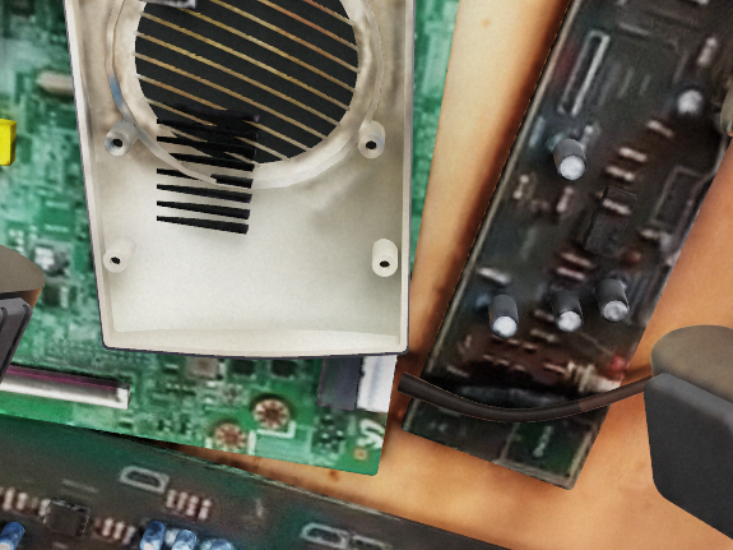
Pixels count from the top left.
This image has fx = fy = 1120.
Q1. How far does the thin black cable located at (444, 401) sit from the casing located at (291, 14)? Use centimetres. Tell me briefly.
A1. About 10 cm, straight-line.

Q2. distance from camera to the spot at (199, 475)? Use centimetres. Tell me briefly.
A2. The camera is 29 cm from the spot at (199, 475).

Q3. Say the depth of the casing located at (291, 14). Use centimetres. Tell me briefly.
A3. 23 cm from the camera.

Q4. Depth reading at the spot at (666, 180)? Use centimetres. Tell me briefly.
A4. Close to 25 cm.

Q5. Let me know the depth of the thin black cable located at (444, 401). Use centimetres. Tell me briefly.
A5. That's 27 cm.

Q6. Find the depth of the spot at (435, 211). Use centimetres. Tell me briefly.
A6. Around 26 cm.

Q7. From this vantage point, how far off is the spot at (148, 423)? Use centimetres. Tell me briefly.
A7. It's about 28 cm away.

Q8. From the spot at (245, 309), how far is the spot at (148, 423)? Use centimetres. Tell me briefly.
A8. I'd say 5 cm.

